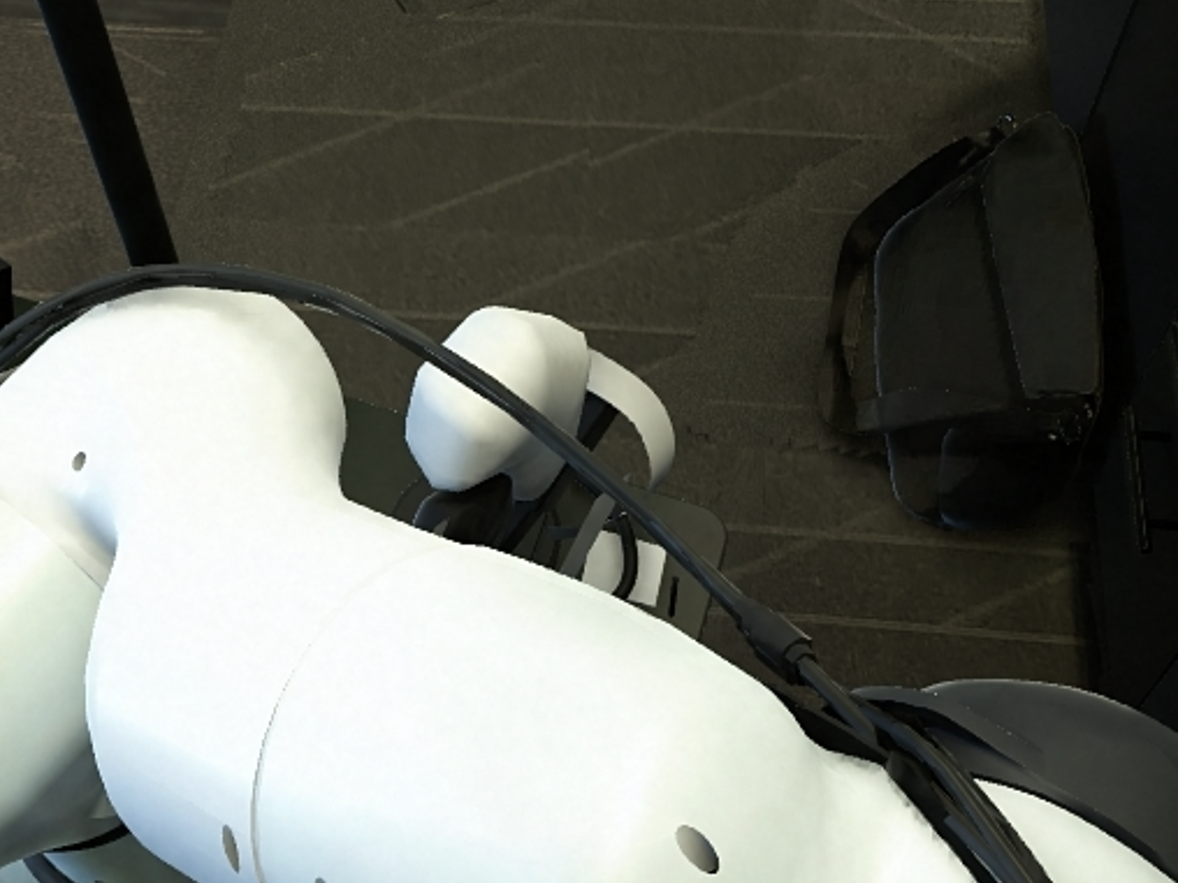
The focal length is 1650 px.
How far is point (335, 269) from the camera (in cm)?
214.7
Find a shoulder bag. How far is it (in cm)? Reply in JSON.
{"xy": [1002, 432], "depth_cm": 168.0}
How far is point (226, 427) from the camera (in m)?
0.501
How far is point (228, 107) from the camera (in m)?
2.317
